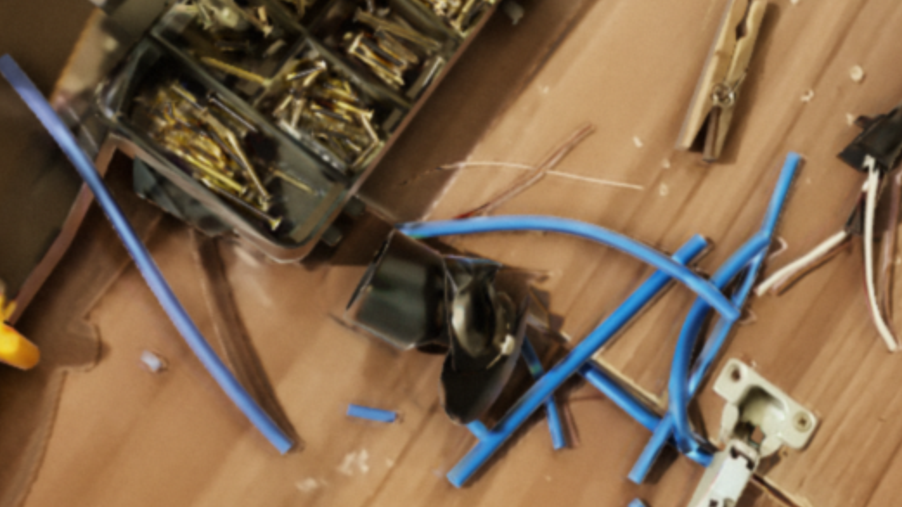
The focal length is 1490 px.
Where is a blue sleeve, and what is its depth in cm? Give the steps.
Position in the image: (57, 134)
Endpoints: (0, 57), (283, 453)
Size in the image = sqrt((283 - 0)^2 + (453 - 57)^2) = 487 px
Real size ≈ 16.5 cm
Depth = focal length * real size / size in the image = 1490 * 16.5 / 487 = 50.5 cm
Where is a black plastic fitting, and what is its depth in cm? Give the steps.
Position in the image: (440, 289)
Endpoints: (379, 249), (510, 374)
Size in the image = sqrt((510 - 379)^2 + (374 - 249)^2) = 181 px
Real size ≈ 6.7 cm
Depth = focal length * real size / size in the image = 1490 * 6.7 / 181 = 55.2 cm
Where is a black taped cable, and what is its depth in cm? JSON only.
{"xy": [869, 146], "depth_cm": 60.1}
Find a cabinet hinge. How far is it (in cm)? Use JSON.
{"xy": [729, 480], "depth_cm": 56.1}
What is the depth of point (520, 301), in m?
0.56
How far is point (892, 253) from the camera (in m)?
0.61
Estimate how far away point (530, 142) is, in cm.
58.1
